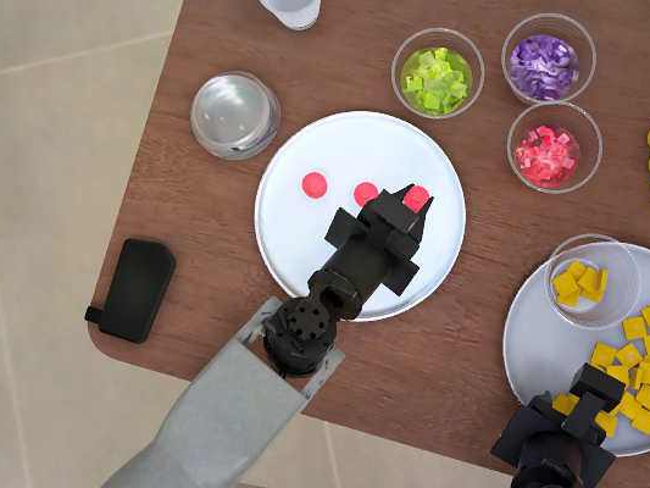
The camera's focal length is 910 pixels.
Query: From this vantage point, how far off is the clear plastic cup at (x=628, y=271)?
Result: 36.8 inches
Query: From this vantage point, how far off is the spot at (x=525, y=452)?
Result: 33.8 inches
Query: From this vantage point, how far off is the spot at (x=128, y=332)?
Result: 40.9 inches
